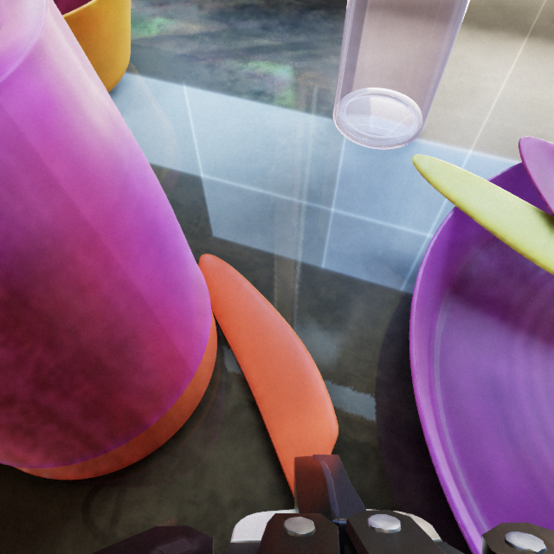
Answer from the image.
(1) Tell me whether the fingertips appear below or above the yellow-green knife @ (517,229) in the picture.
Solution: In the picture, the fingertips are below the yellow-green knife @ (517,229).
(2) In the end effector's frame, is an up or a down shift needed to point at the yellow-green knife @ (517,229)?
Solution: Move the gripper up.
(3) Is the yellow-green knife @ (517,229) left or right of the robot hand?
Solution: It's right for the yellow-green knife @ (517,229).
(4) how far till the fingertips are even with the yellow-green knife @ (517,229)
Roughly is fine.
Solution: 2 cm forward.
